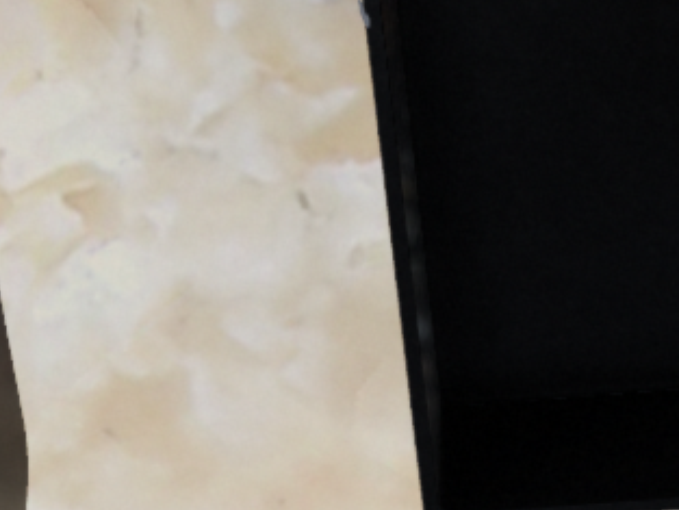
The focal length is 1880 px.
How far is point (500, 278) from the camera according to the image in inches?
10.54

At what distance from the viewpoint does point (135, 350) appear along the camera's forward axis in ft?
1.481

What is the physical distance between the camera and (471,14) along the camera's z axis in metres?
0.249

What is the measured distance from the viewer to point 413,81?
0.833ft

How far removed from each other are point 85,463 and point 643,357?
224mm

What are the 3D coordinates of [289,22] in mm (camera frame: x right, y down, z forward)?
(-11, -51, 410)

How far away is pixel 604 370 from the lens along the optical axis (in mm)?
274

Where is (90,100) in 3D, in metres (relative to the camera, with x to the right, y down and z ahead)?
(-0.055, -0.034, 0.421)

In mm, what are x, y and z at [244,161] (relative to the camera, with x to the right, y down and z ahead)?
(-21, -21, 426)

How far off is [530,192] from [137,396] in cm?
21.4

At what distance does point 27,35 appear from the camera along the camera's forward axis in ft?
1.360

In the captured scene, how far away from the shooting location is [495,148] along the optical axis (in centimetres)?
25.8

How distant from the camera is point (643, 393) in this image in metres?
0.275

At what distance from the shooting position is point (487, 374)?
0.904ft
